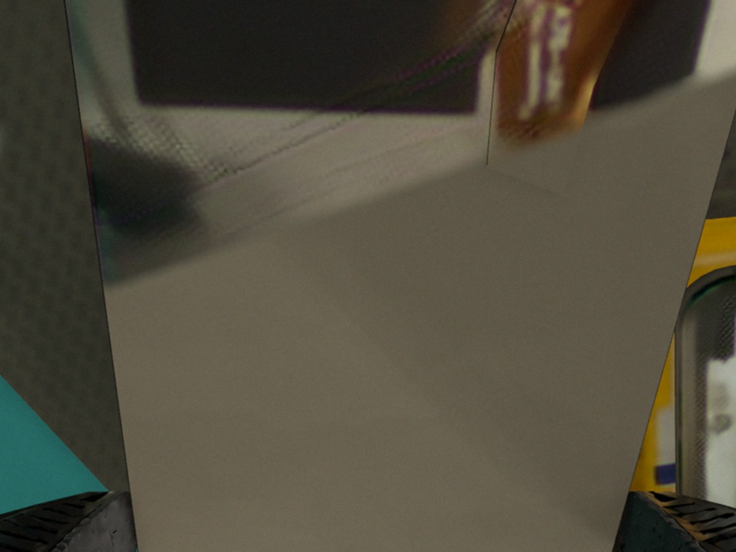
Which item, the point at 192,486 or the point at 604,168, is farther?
the point at 192,486

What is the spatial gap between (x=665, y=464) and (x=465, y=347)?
0.239 ft

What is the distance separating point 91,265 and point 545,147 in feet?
0.28

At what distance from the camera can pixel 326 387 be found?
12.4cm

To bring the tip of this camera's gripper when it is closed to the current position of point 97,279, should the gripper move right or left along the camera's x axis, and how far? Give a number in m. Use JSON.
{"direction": "left", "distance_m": 0.046}

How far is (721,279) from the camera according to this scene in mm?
144

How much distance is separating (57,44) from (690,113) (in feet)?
0.29

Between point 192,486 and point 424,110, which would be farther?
point 192,486

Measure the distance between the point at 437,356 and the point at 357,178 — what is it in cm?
2.7

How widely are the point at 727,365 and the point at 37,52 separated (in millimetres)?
115

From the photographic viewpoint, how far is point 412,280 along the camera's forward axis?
0.12 meters

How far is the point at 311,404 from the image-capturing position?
0.13 m

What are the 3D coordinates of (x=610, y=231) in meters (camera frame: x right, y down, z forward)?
(0.028, -0.005, 0.111)

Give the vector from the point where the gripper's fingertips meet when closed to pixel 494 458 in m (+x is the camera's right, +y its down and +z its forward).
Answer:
(0.015, -0.008, -0.017)

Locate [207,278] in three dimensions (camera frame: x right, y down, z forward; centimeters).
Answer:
(-1.9, 0.0, 11.5)

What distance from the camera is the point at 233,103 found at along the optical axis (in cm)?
10.2

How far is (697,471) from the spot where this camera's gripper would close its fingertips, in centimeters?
5.8

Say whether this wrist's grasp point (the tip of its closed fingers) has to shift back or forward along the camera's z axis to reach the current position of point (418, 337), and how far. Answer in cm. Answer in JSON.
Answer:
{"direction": "back", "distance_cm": 2.9}

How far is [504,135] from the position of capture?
10.4 cm

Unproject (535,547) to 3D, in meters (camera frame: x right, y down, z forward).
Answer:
(0.024, 0.040, 0.142)

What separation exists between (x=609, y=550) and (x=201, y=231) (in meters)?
0.08

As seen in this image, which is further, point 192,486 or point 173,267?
point 192,486

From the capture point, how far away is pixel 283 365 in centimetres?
12.2

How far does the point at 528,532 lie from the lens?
14.0 centimetres

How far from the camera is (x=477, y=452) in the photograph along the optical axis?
0.430ft
